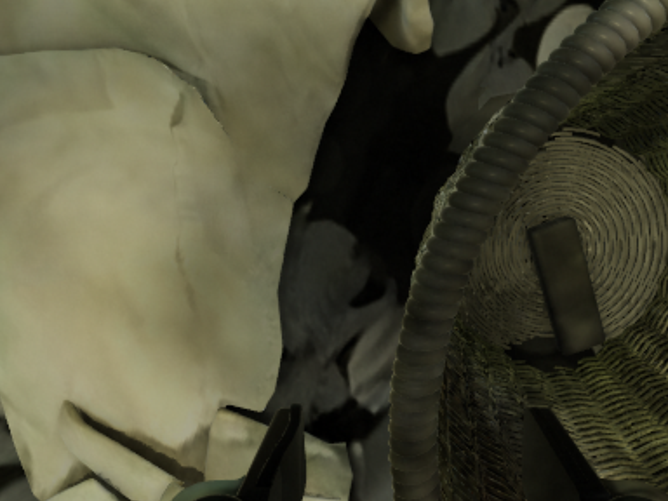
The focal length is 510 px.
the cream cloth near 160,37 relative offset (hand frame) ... Left by 139 mm, up by 145 mm and forward by 189 mm
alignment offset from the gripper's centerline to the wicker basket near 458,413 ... Right by 29 mm and down by 54 mm
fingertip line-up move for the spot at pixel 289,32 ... Left by 63 mm and up by 147 mm
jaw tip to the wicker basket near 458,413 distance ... 140 mm
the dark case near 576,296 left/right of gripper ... Right
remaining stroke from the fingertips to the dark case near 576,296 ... 249 mm
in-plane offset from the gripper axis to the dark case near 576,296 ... Right by 132 mm and down by 22 mm
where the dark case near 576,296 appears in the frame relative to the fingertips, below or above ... Above
